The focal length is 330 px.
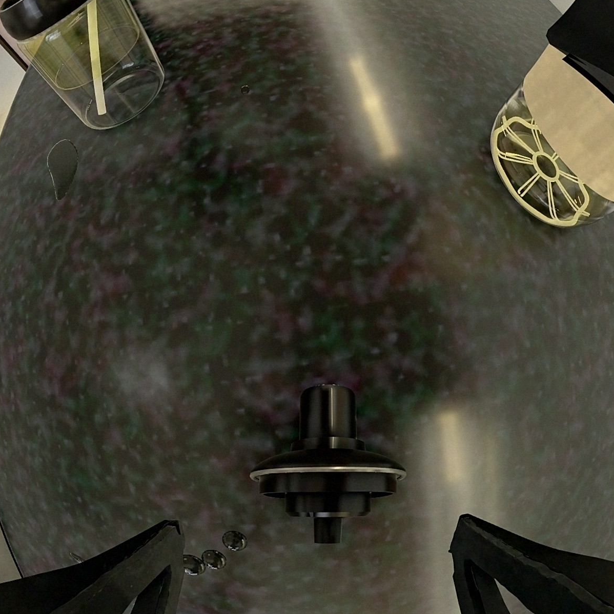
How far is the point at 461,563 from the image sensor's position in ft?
0.217

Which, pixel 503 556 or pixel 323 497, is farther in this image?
pixel 323 497

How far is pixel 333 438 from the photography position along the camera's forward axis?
0.341ft

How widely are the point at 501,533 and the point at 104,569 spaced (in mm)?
91

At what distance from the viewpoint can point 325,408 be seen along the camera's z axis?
0.113 meters

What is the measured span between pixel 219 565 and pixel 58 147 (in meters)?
0.267

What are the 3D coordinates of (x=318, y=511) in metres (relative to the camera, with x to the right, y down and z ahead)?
(0.004, 0.063, 0.089)

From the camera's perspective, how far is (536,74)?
3.66 inches

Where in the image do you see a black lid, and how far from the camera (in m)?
[336,468], 0.085 m

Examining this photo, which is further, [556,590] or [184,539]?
[184,539]

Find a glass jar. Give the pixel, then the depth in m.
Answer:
(85, 30), 0.089 m

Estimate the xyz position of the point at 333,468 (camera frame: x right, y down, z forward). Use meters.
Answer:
(0.007, 0.045, 0.085)

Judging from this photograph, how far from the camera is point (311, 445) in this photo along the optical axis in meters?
0.104

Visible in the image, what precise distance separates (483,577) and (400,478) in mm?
50

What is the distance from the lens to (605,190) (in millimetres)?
93

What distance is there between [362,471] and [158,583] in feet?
0.220

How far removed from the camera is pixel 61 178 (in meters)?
0.157

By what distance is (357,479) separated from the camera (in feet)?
0.285
